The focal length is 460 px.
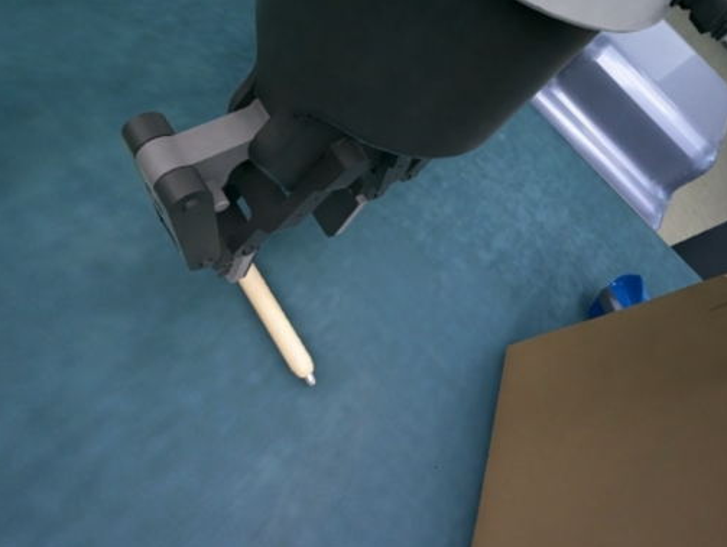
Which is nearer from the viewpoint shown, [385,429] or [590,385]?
[590,385]

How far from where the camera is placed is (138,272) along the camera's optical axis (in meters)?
0.255

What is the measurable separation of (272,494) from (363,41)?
0.739 feet

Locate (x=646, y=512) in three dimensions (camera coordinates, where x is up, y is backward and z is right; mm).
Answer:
(-96, -186, 114)

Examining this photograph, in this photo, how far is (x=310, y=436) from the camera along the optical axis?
25.9 centimetres

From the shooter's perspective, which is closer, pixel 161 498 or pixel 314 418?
pixel 161 498

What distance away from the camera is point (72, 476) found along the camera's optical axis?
21.0 cm

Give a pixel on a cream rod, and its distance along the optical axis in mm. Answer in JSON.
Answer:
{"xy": [253, 284], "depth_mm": 266}

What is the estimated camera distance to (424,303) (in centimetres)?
32.5

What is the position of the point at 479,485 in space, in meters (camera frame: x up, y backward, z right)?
(-0.133, -0.290, 0.073)

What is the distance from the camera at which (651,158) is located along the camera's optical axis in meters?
0.570

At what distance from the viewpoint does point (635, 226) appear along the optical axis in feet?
1.531

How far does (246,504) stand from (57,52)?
288 mm

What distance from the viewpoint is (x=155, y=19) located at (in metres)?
0.324

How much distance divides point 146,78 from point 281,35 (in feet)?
0.819

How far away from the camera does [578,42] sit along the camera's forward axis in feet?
0.294

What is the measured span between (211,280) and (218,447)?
0.093 meters

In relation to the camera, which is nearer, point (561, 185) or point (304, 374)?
point (304, 374)
